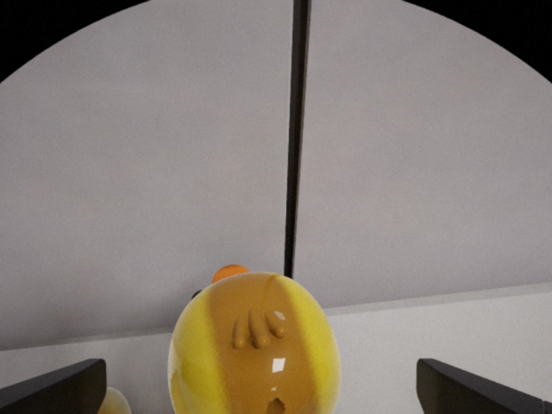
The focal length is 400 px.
Distance of point 248,217 from camera < 30cm? Reply YES or NO.
YES.
Work out how far point 281,200 is from the camera's viewpoint. Tell me briefly.
Roughly 16.6cm from the viewpoint.
I wonder if point 129,107 is further away from the camera than point 355,175. Reply YES or NO.
NO.
Can you see whether point 489,119 or point 365,227 is farther from the camera? Tell me briefly.
Farther: point 365,227
What depth does the camera see point 544,326 at? Tell me briefly.
22.4cm.
What's the as-the-crow-flies distance from point 544,326 to point 129,107? Tell me briefly.
I'd say 24.2cm.
